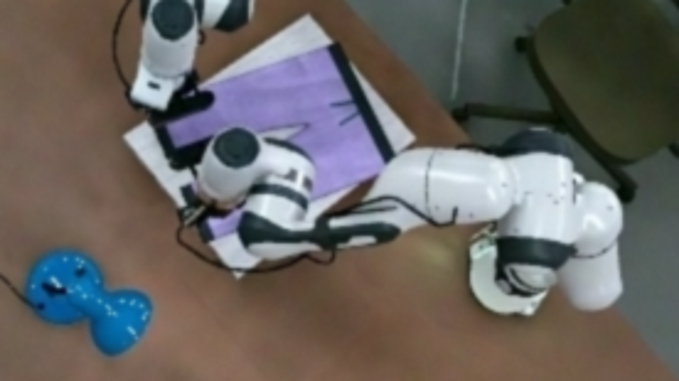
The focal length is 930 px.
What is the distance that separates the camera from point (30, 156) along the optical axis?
72.60 inches

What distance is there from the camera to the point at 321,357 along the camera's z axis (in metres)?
1.863

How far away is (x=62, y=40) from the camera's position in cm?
194.0

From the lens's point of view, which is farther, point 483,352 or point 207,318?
point 483,352

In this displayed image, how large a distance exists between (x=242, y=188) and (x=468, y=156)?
0.363 metres

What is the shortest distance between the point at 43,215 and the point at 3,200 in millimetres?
81

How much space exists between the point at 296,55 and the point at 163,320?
24.35 inches

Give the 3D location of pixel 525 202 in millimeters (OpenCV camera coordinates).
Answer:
(267, 17, 1345)

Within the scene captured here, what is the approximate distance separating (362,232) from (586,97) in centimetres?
136.1

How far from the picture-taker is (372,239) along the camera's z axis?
1.375m

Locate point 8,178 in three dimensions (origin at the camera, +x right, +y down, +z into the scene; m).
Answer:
(-0.657, -0.025, 1.819)

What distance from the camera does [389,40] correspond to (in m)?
2.988

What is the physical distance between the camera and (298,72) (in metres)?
1.949

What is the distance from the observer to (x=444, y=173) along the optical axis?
1.318 m

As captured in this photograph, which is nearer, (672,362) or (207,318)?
(207,318)

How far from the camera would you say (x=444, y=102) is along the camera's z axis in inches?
116.71
